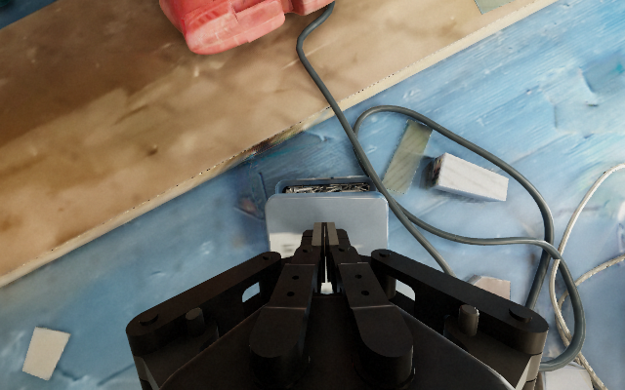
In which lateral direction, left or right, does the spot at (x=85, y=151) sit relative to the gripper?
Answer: Left
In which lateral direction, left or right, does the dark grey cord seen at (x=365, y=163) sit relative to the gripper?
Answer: Right
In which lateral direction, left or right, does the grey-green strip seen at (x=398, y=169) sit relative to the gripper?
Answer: Right
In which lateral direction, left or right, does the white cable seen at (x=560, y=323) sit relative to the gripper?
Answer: Right
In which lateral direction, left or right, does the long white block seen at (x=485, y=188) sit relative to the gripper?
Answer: Right
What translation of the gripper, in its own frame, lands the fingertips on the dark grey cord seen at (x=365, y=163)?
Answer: Right: 3.6 cm, up: 4.4 cm, forward: 6.1 cm
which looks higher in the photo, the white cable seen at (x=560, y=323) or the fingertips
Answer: The fingertips
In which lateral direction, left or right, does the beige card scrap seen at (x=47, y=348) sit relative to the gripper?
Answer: Left
